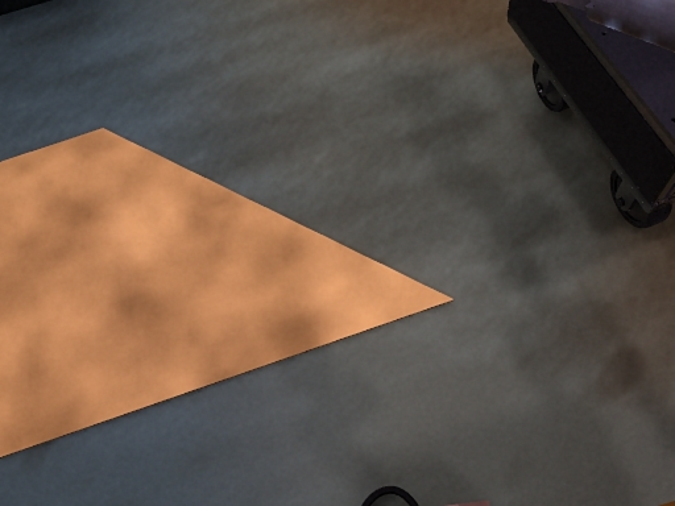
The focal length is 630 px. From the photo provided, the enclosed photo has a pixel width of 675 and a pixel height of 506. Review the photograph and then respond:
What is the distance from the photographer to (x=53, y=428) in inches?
50.55

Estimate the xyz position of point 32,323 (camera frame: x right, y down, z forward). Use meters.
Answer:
(-0.676, 0.156, 1.393)

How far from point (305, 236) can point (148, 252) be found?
363 mm

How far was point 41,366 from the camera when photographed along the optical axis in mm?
1346

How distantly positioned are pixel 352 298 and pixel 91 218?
0.663m

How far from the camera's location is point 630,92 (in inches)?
39.65

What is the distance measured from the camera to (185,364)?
130.8cm

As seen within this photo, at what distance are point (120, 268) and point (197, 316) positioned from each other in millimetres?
229

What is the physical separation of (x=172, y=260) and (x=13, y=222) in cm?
42.9

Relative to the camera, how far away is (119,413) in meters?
1.281

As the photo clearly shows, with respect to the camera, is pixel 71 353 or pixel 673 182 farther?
pixel 71 353

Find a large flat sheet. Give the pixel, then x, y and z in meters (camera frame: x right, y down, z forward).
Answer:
(103, 282), at (-0.526, 0.067, 1.415)

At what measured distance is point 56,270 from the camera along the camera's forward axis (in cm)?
144.4

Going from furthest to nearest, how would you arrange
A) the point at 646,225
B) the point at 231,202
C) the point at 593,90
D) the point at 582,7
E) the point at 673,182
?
the point at 231,202 > the point at 646,225 > the point at 593,90 > the point at 673,182 > the point at 582,7

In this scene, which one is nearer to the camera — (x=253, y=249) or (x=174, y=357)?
(x=174, y=357)

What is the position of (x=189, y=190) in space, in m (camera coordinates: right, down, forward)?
(-0.352, -0.149, 1.493)

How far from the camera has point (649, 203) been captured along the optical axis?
108.0cm

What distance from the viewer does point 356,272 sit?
4.426ft
